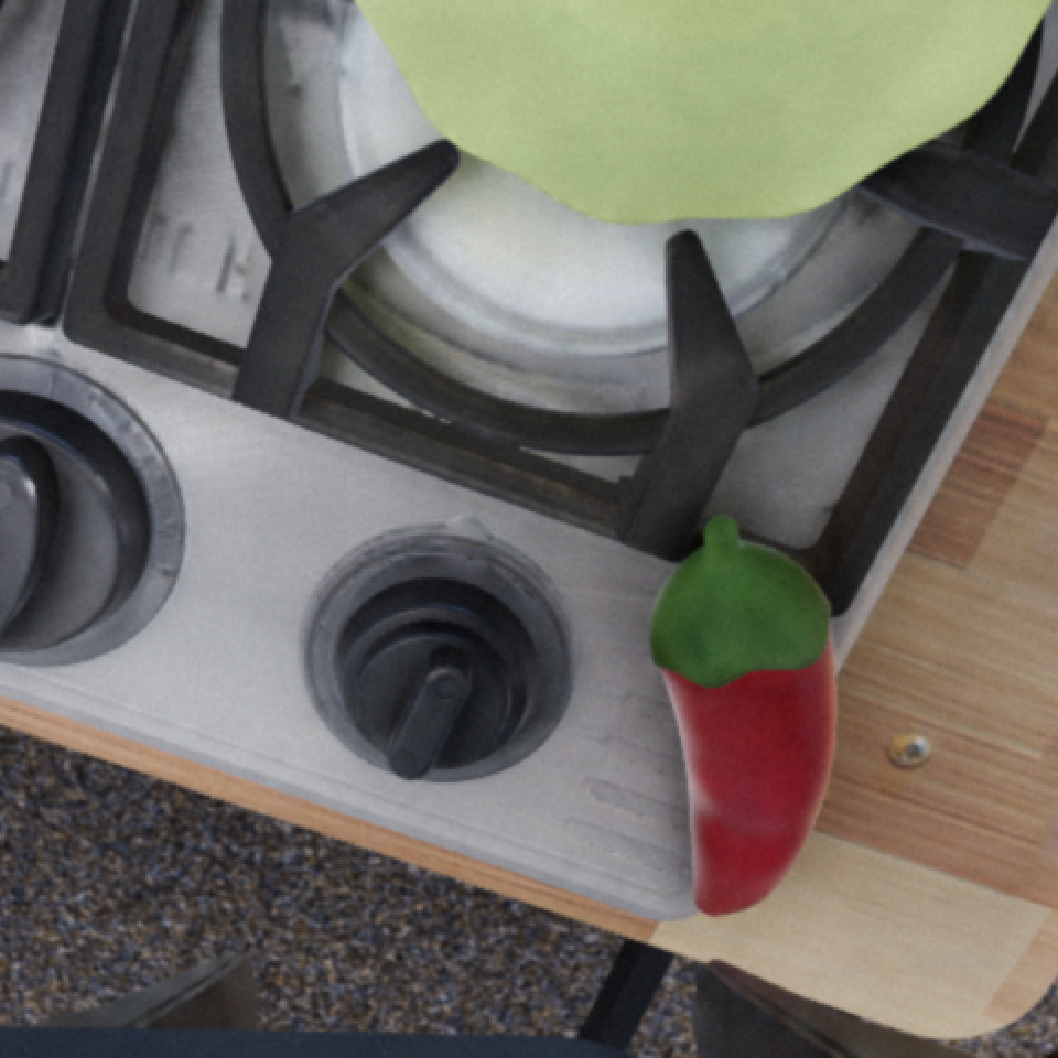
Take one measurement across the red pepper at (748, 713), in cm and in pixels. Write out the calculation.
Actual span ≈ 2.4 cm
Edges: (677, 719), (837, 706)
Span in pixels = √((837 - 677)² + (719 - 706)²) = 161 px
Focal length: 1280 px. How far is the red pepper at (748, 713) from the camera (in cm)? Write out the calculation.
Depth = focal length × actual span / span in pixels = 1280 × 2.4 / 161 = 19.1 cm
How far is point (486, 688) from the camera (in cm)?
21.5
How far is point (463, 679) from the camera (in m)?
0.207
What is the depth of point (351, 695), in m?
0.223
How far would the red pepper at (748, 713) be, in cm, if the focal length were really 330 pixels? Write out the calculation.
Depth = focal length × actual span / span in pixels = 330 × 2.4 / 161 = 4.9 cm
